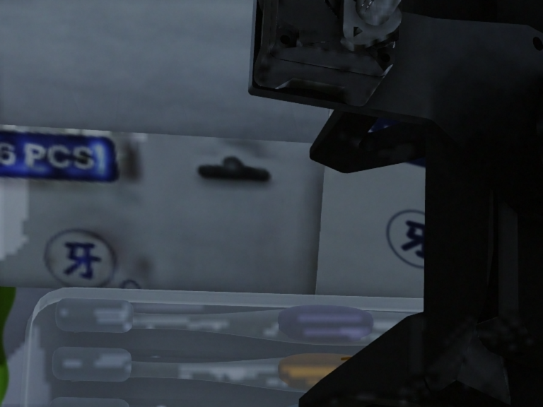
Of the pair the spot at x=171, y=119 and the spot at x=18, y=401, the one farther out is the spot at x=171, y=119.
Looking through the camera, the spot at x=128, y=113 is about 0.692 metres away.
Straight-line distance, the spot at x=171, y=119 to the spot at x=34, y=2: 0.078 metres.
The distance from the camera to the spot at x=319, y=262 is 0.607 metres.
